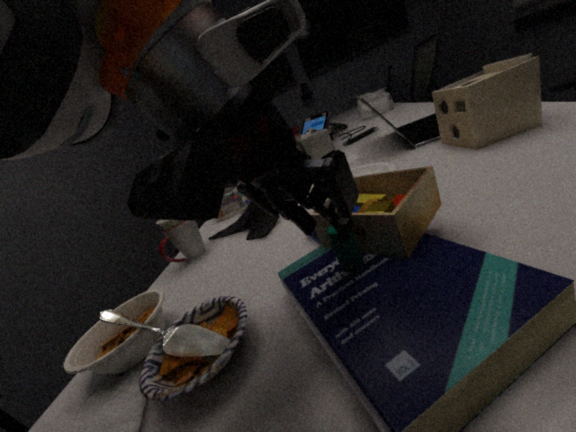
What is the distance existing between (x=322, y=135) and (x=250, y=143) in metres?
0.833

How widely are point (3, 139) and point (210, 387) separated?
0.979 feet

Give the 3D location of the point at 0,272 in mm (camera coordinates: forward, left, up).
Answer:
(1136, 1348, -264)

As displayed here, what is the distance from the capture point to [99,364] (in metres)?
0.340

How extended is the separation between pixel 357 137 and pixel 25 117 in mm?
1202

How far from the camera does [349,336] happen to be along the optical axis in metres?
0.227

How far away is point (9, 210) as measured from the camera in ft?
4.075

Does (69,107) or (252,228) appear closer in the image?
(69,107)

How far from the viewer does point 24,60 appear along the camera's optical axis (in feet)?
0.362

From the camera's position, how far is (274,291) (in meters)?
0.403

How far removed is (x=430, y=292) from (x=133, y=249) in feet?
6.852

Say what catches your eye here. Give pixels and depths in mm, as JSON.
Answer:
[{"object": "blue book", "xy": [453, 327], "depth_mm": 196}, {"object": "wooden shape sorter cube", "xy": [515, 107], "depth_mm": 523}, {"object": "black cloth", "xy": [260, 219], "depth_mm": 669}, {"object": "laptop", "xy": [425, 136], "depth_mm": 767}]

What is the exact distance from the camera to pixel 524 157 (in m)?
0.450

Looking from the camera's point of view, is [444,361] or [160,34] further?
[444,361]

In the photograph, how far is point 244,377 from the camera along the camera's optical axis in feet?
0.923

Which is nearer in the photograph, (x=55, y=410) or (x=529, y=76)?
(x=55, y=410)

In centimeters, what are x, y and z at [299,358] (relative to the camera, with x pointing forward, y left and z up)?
(27.4, -1.3, -16.1)

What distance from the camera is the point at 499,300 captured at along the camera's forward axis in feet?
0.654
